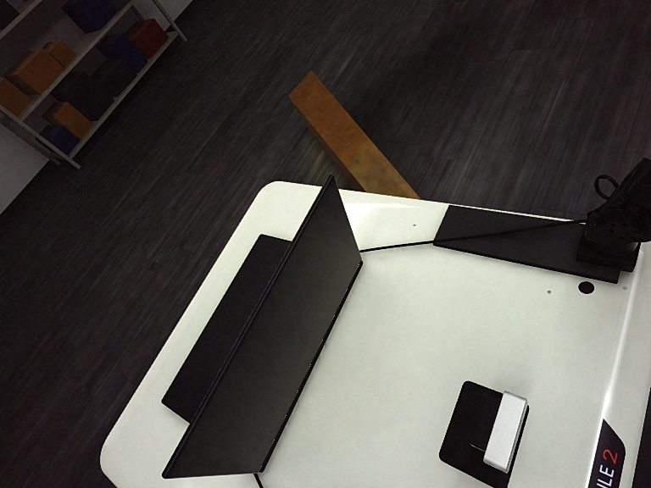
What's the depth of the laptop at column 247, row 361 in this frame? -> Roughly 47 centimetres
i need the depth for the spot at column 392, row 158 -> Roughly 194 centimetres
Which is closer to where the photo was taken from, the spot at column 626, row 354 or the spot at column 490, row 167? -> The spot at column 626, row 354
What's the depth to the spot at column 584, row 101? -> Roughly 165 centimetres
How far back from the lens is the spot at column 553, row 211? -> Roughly 146 centimetres
Camera-to-spot at column 632, row 95 range? -> Roughly 157 centimetres
How far does the camera sit from the spot at column 437, row 177? -> Roughly 176 centimetres
